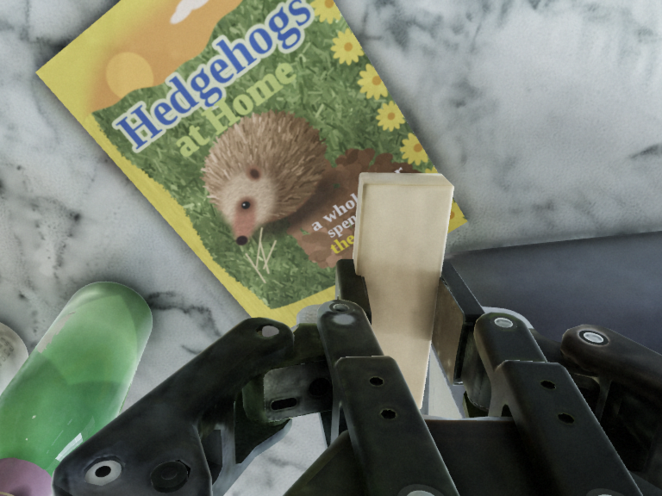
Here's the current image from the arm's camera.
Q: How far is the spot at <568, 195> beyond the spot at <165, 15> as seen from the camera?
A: 0.063m
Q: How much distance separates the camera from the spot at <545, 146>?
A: 0.281m
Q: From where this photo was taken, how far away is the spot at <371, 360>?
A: 0.101m
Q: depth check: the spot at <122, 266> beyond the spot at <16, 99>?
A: Yes
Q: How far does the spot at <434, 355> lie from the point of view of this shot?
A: 0.308m
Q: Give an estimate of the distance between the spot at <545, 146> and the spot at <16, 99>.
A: 0.267m
